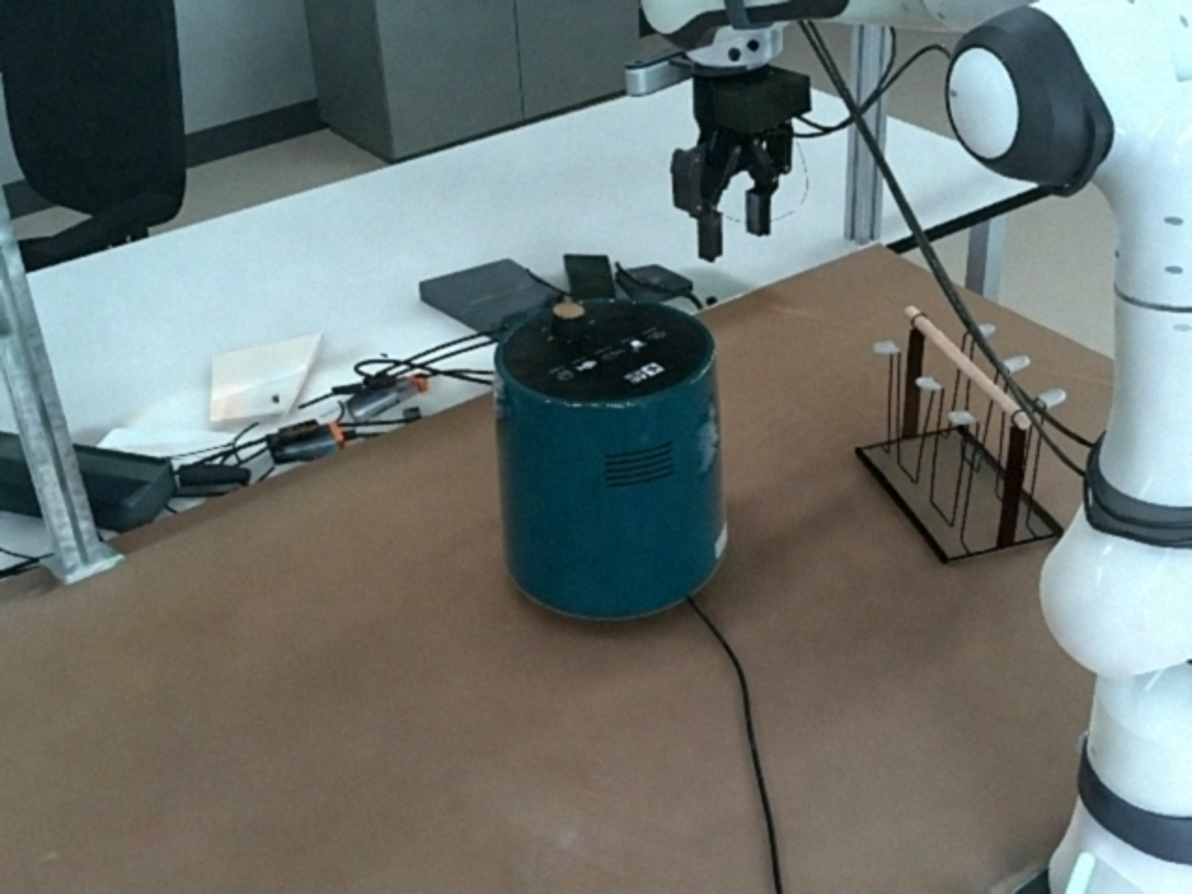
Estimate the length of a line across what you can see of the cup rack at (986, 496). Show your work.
Physical size: about 26.7 cm
Edges: (874, 344), (1027, 545)
Apparent size = sqrt((1027 - 874)^2 + (545 - 344)^2) = 253 px
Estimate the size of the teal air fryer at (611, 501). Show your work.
Physical size: about 32.5 cm
Edges: (601, 298), (618, 619)
Apparent size = sqrt((618 - 601)^2 + (619 - 298)^2) = 321 px
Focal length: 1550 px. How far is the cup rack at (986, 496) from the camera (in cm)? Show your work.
Depth = focal length * physical size / apparent size = 1550 * 26.7 / 253 = 163.6 cm
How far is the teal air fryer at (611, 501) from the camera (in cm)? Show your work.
Depth = focal length * physical size / apparent size = 1550 * 32.5 / 321 = 156.9 cm
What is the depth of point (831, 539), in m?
1.665
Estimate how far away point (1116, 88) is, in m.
0.932
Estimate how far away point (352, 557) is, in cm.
167.9
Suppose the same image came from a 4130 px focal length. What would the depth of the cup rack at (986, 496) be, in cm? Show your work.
Depth = focal length * physical size / apparent size = 4130 * 26.7 / 253 = 435.9 cm
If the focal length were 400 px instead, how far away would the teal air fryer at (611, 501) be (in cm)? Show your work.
Depth = focal length * physical size / apparent size = 400 * 32.5 / 321 = 40.5 cm
